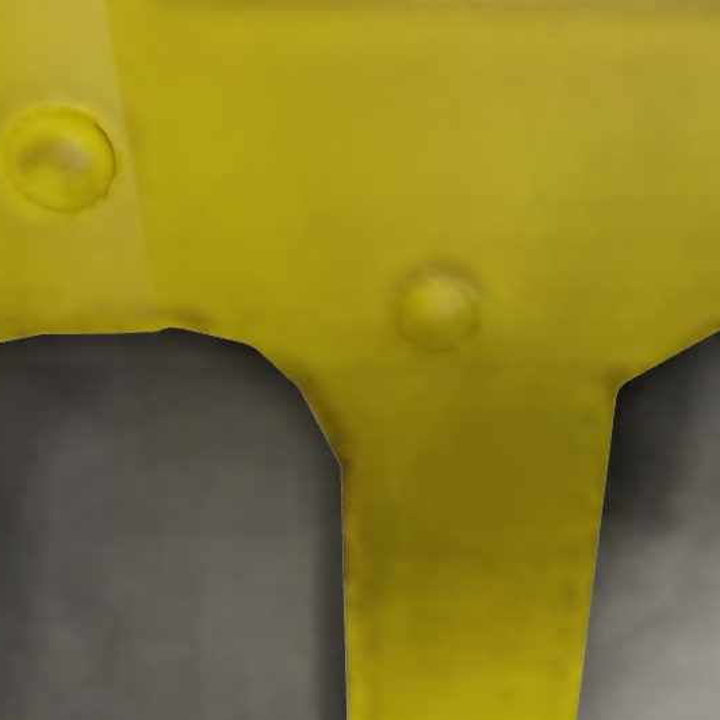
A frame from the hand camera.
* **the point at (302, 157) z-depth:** 10.1 centimeters.
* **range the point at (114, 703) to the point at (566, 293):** 6.5 centimeters.
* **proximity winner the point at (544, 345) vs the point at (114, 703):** The point at (544, 345).
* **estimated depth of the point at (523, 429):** 11.2 centimeters.
